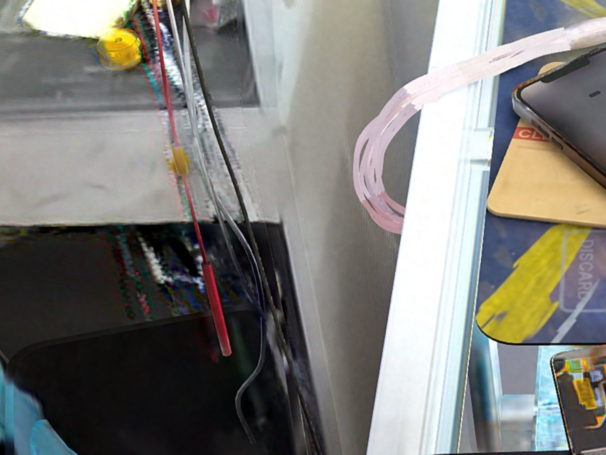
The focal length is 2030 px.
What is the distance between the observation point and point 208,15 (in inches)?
68.90

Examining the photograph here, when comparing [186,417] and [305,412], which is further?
[186,417]

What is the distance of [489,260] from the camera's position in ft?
3.411

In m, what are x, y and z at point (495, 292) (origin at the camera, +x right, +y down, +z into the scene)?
(0.097, 0.033, 1.021)

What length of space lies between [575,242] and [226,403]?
964 millimetres

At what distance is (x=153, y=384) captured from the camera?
76.48 inches

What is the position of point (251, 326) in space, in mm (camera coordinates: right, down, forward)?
(-49, 93, 1911)

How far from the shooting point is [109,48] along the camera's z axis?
1715 millimetres

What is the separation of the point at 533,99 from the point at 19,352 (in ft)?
2.945

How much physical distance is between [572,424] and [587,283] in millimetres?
100

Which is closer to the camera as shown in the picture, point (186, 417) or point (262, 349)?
point (262, 349)

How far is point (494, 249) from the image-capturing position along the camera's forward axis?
3.431ft

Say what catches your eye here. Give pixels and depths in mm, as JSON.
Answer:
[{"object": "yellow spool", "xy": [118, 56], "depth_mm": 1711}, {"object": "grey phone", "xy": [572, 106], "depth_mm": 1103}, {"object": "tan flat packet", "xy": [521, 186], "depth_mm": 1074}, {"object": "pink strap", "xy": [471, 71], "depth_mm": 1152}]

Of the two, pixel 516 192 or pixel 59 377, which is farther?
pixel 59 377

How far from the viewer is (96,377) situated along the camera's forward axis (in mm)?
1930

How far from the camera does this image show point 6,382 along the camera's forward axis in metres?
1.870

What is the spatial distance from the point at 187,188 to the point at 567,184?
67.9cm

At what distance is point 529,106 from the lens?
3.638 feet
